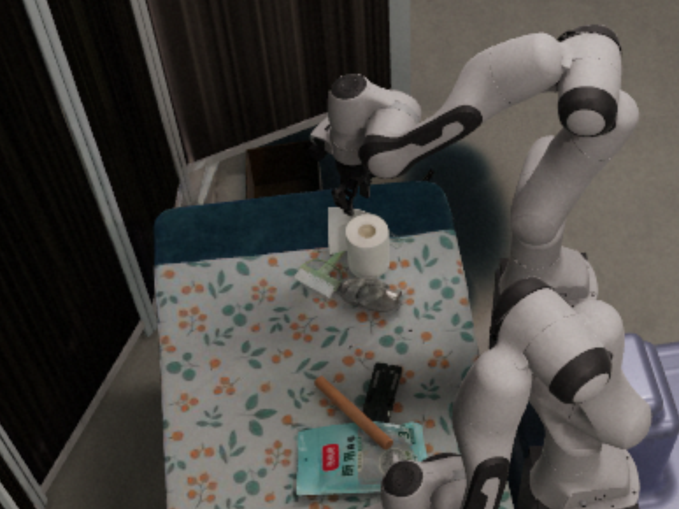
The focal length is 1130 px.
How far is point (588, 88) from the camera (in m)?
1.955
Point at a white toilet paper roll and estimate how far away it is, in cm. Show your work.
Position in the image: (348, 237)
Opposite edges: (358, 208), (358, 271)
Size in pixels = 271 − 208 = 63 px
Physical size ≈ 14.3 cm
Depth = focal length × physical size ÷ size in pixels = 1130 × 14.3 ÷ 63 = 256.5 cm
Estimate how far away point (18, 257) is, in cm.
264.7
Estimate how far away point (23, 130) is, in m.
2.511
